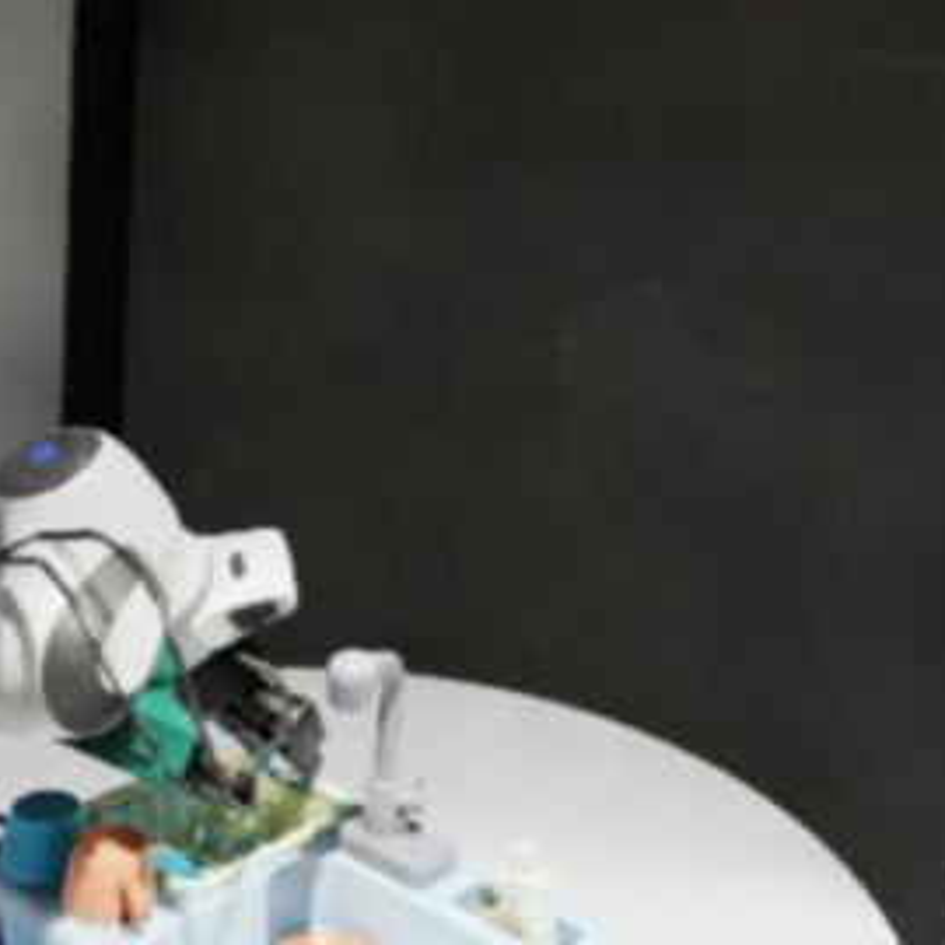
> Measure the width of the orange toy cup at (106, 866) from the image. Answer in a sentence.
To grasp the orange toy cup at (106, 866), the gripper must open about 0.05m.
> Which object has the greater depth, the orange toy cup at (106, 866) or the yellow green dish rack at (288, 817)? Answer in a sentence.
In this photo, of the orange toy cup at (106, 866) and the yellow green dish rack at (288, 817), the more distant one is the yellow green dish rack.
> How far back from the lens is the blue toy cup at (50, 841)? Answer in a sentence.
Along the camera's viewing axis, the blue toy cup at (50, 841) is 0.93m out.
